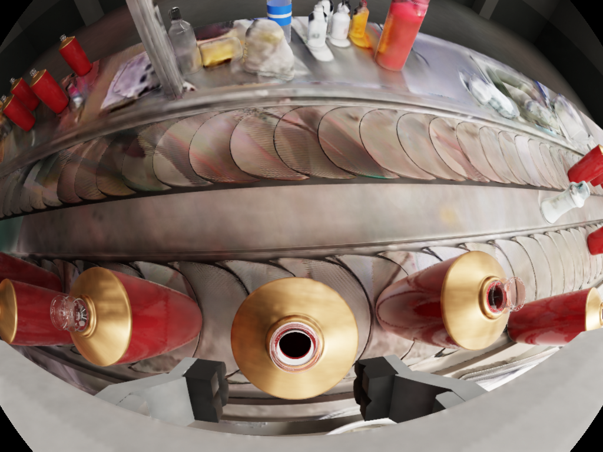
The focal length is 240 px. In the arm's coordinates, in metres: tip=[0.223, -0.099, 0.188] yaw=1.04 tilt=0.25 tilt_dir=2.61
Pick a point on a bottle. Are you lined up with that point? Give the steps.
Bottle: at (269, 332)
Spot straight below the gripper: (291, 342)
Error right in the picture ≈ -0.011 m
Error up in the picture ≈ 0.015 m
Picture right, in the arm's axes = (cos(yaw), sin(yaw)) = (cos(1.04), sin(1.04)) = (0.506, 0.862)
Picture up, in the arm's axes = (-sin(yaw), cos(yaw)) = (-0.862, 0.506)
Move = error right × picture right + error up × picture up = -0.011 × (0.506, 0.862) + 0.015 × (-0.862, 0.506) = (-0.018, -0.002) m
Target = tip + move = (0.223, -0.099) + (-0.018, -0.002) = (0.205, -0.101) m
Length of the move = √((-0.018)² + (-0.002)²) = 0.018 m
Lined up (within 0.02 m)? 0.018 < 0.02, so yes
